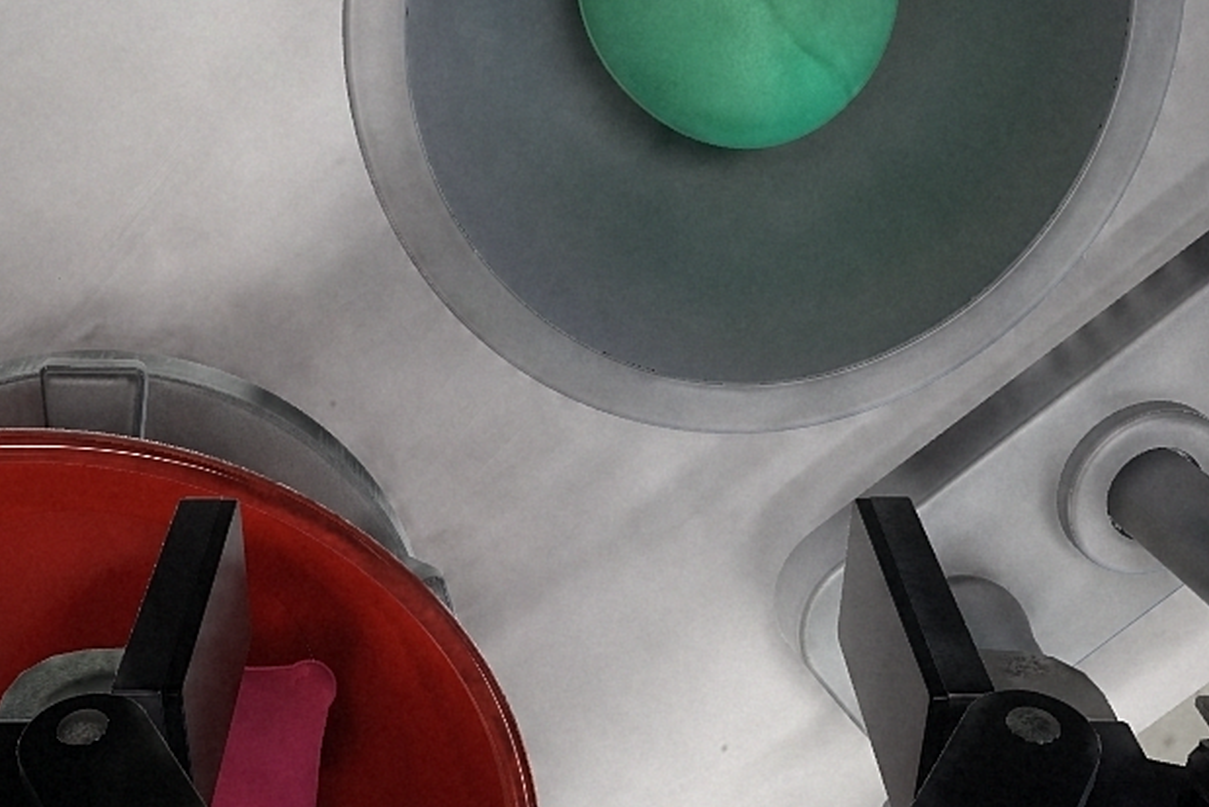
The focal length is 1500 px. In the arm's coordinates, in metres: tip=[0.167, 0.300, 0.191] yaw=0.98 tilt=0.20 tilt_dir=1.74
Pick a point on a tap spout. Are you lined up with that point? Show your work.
Tap spout: pixel (1143, 505)
Where the gripper would land: (451, 287)
Error right in the picture: about 0.133 m
Error up in the picture: about -0.042 m
Picture right, in the arm's axes = (cos(yaw), sin(yaw)) = (cos(0.98), sin(0.98)) = (0.557, 0.830)
Picture up, in the arm's axes = (-sin(yaw), cos(yaw)) = (-0.830, 0.557)
Move = error right * picture right + error up * picture up = 0.133 * (0.557, 0.830) + (-0.042) * (-0.830, 0.557) = (0.109, 0.087) m
Goal = tip + move = (0.167, 0.300) + (0.109, 0.087) = (0.276, 0.387) m
Distance to move = sqrt(0.109^2 + 0.087^2) = 0.139 m
Lined up (within 0.02 m)? 0.139 >= 0.02, so no
